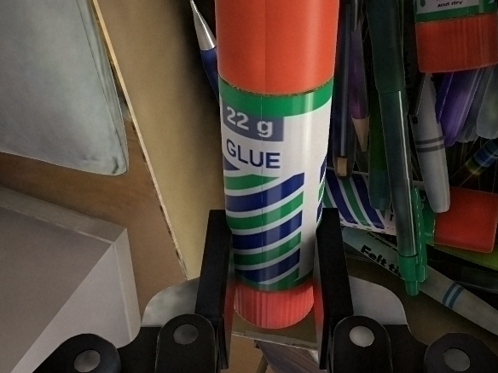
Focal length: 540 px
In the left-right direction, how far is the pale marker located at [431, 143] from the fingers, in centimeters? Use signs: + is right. 6.1
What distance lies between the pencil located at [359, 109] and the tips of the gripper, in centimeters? 7.6
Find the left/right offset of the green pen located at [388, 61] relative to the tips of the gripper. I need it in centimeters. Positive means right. 4.0
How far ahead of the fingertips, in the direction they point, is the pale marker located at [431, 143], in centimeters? 5.9
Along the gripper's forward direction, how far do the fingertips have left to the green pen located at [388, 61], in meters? 0.059
